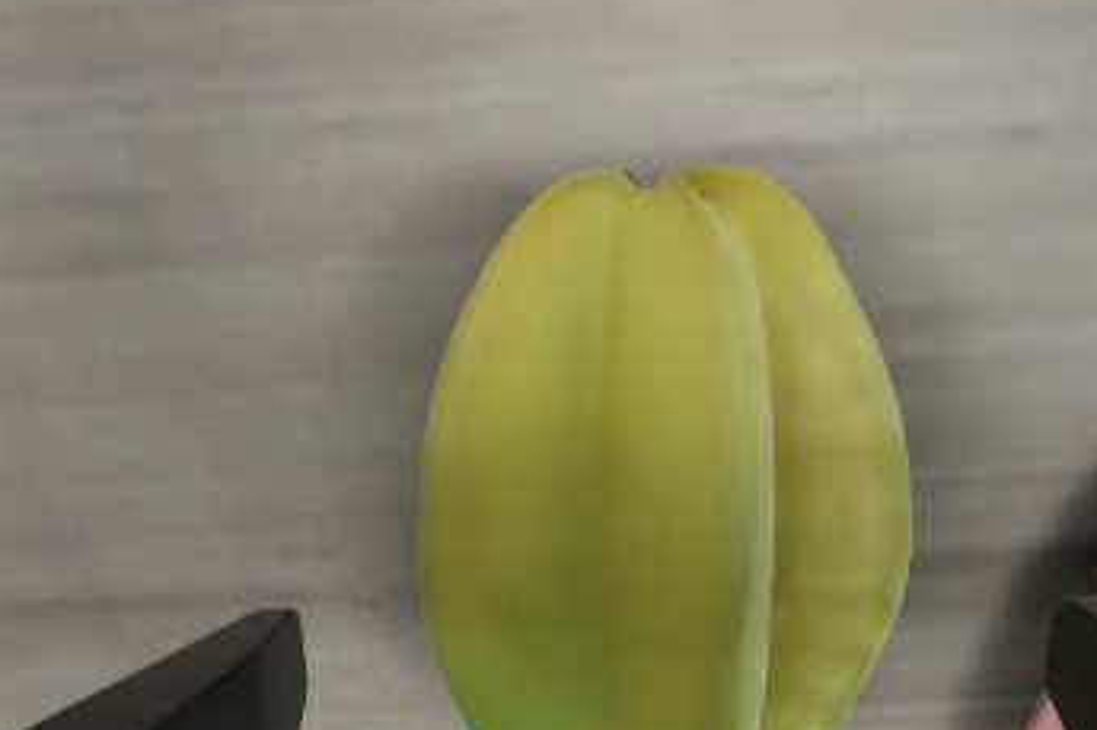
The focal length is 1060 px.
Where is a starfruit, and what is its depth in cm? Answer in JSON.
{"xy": [610, 457], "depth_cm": 11.4}
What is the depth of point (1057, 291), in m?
0.152
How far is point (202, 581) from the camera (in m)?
0.171
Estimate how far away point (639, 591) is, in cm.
11.6
